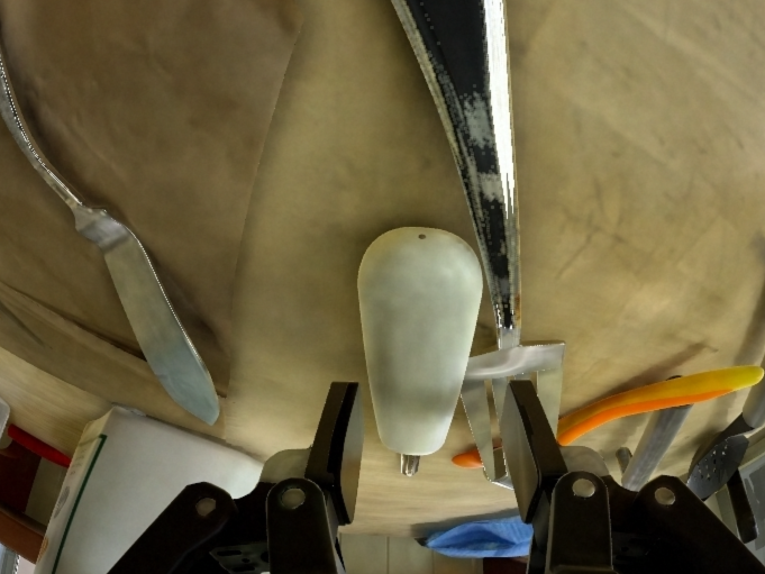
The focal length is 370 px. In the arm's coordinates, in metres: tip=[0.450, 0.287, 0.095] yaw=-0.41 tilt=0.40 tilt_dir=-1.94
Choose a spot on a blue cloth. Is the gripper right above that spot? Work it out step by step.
Blue cloth: pixel (513, 538)
Going straight down, the gripper lands at: (431, 363)
Gap right in the picture: about 0.106 m
Gap up in the picture: about -0.337 m
Picture right, in the arm's axes = (cos(yaw), sin(yaw)) = (cos(-0.41), sin(-0.41)) = (0.917, -0.399)
Picture up, in the arm's axes = (-sin(yaw), cos(yaw)) = (0.399, 0.917)
Move = gap right * picture right + gap up * picture up = 0.106 * (0.917, -0.399) + (-0.337) * (0.399, 0.917) = (-0.037, -0.351) m
Target = tip + move = (0.450, 0.287) + (-0.037, -0.351) = (0.413, -0.064) m
Distance to move = sqrt((-0.037)^2 + (-0.351)^2) = 0.353 m
Lined up (within 0.02 m)? 0.353 >= 0.02, so no
